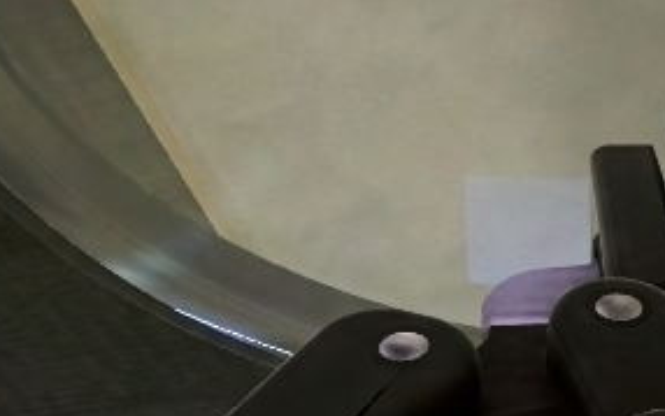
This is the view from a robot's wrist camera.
For the log: distance between point (642,242) and point (77,393)? (in m)
1.41
Which is closest to the camera between point (466,345) and point (77,393)?
point (466,345)
Please report the distance between the lens and point (570,319). (in m)
0.12
